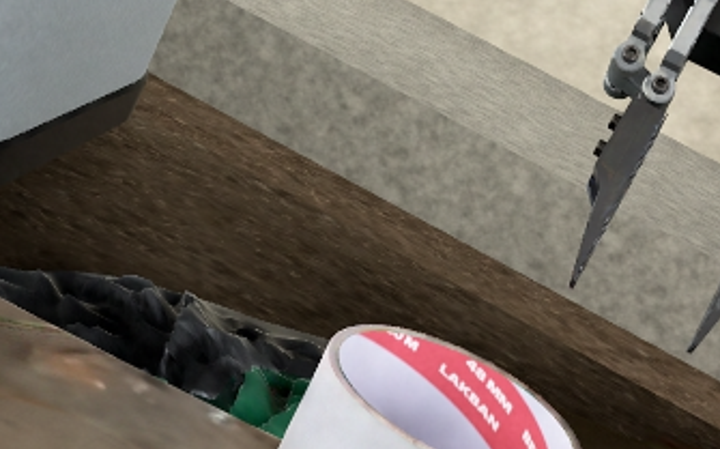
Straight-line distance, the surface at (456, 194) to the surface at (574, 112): 45 centimeters.
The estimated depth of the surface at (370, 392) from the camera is 46 centimeters.
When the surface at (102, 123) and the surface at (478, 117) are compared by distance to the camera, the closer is the surface at (102, 123).
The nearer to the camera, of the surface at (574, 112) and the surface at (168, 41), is the surface at (168, 41).
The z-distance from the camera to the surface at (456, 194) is 183 centimeters.
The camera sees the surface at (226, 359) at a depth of 106 centimeters.
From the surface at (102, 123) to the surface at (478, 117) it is 61 centimeters.
